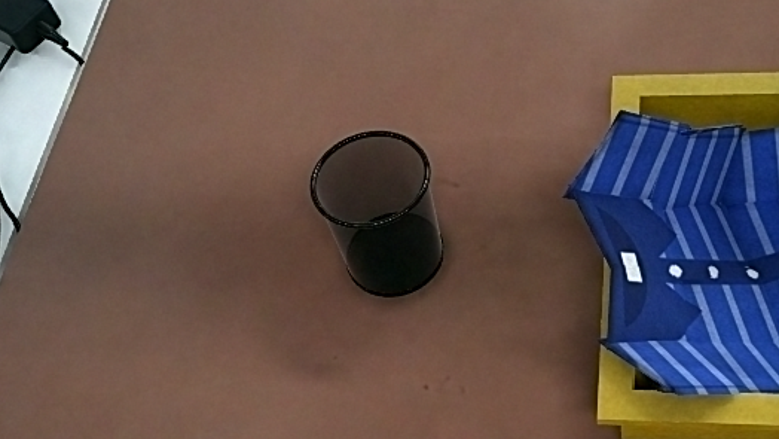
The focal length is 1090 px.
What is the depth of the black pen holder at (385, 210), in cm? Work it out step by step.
True span: about 13.0 cm
Edge pixels: (362, 132), (390, 297)
Span in the image = sqrt((390 - 362)^2 + (297 - 132)^2) = 167 px
Distance from the camera = focal length * true span / span in the image = 1090 * 13.0 / 167 = 84.9 cm
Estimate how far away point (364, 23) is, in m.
1.034
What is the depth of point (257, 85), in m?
1.009
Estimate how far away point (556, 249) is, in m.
0.863
